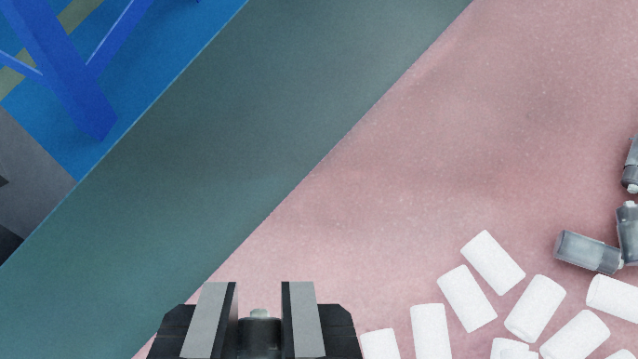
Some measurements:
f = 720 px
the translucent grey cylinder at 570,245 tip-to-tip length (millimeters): 27
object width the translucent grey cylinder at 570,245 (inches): 0.5
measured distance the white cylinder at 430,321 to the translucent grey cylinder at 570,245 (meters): 0.066
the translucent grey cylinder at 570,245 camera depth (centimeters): 29.2
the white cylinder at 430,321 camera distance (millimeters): 283
